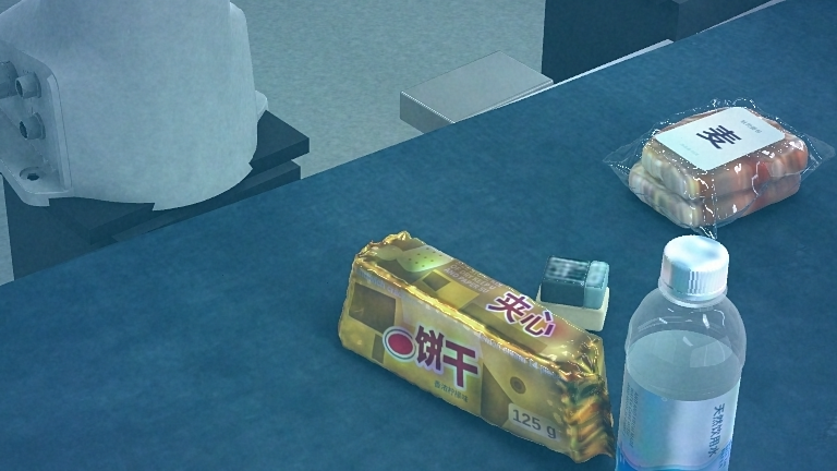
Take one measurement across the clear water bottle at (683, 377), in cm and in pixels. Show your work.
Real size ~ 5.5 cm
Edges: (624, 372), (739, 382)
Size in the image = sqrt((739 - 624)**2 + (382 - 372)**2) = 115 px
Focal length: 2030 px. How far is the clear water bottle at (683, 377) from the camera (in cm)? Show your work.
Depth = focal length * real size / size in the image = 2030 * 5.5 / 115 = 97.1 cm
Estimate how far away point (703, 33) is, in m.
1.48
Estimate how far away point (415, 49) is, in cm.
301.3
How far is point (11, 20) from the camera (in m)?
1.30
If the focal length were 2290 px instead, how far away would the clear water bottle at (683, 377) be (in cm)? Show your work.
Depth = focal length * real size / size in the image = 2290 * 5.5 / 115 = 109.5 cm
